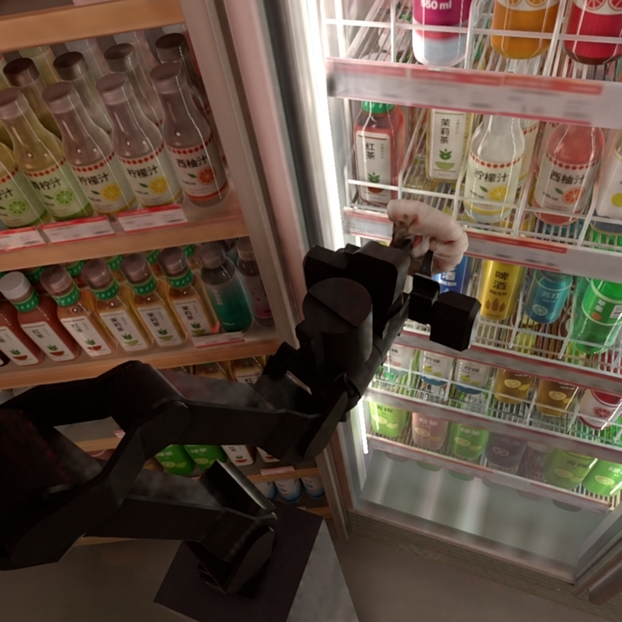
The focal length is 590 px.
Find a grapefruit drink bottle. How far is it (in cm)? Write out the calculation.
Position in the image: (183, 137)
Opposite edges: (161, 63), (214, 205)
Size in the image = sqrt((214 - 161)**2 + (205 - 63)**2) = 152 px
Actual size ~ 19.6 cm
Depth = focal length * actual size / size in the image = 590 * 19.6 / 152 = 76.1 cm
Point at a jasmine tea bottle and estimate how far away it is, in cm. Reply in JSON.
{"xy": [154, 316], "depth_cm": 99.6}
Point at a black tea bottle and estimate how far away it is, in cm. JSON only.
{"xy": [64, 293], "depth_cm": 94.7}
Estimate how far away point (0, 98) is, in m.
0.705
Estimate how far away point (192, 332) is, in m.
1.051
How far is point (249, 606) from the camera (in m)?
0.601
